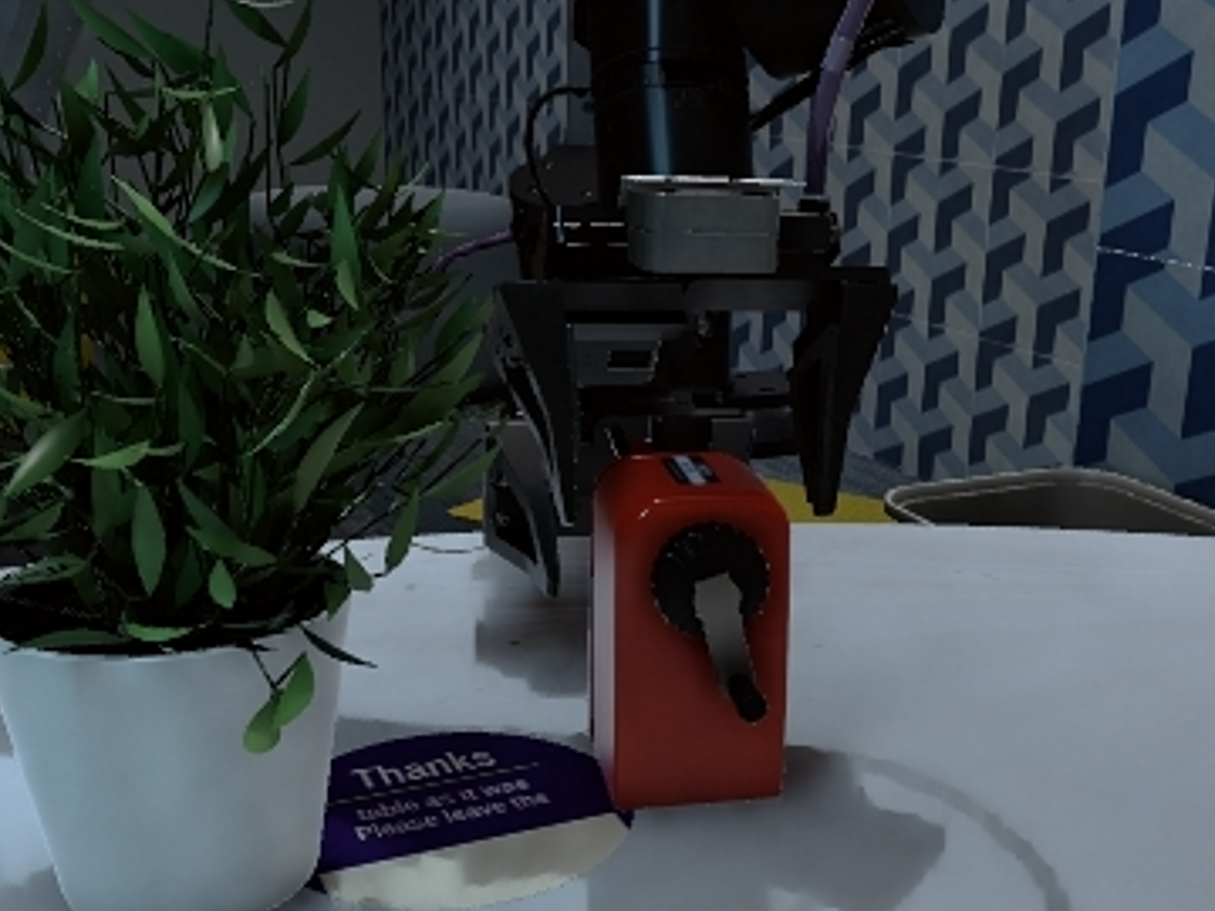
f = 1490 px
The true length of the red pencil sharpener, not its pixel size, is 0.13 m.
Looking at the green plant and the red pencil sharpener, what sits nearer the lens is the green plant.
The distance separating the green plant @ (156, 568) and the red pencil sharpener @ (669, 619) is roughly 0.18 m.
